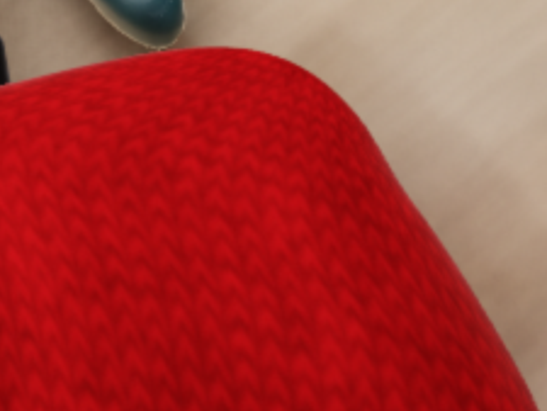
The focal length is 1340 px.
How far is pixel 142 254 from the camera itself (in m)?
0.098

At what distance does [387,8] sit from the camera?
0.167 m

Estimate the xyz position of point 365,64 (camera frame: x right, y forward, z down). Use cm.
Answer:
(1.1, 16.5, -1.7)

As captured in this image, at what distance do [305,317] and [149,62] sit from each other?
2.4 centimetres

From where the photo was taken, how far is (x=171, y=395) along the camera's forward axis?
9.4 centimetres

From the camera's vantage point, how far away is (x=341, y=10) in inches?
6.57

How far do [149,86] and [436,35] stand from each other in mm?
70

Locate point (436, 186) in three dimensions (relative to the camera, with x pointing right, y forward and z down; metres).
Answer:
(0.019, 0.160, -0.002)

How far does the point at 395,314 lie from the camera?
99mm

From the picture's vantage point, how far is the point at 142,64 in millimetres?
105

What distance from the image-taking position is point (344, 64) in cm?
16.5

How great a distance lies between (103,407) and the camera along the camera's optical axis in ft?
0.311

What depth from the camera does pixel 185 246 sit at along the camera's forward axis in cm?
9.8

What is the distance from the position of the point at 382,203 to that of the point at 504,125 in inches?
2.41

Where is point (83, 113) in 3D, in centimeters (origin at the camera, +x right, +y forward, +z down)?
(-1.5, 10.3, -0.7)
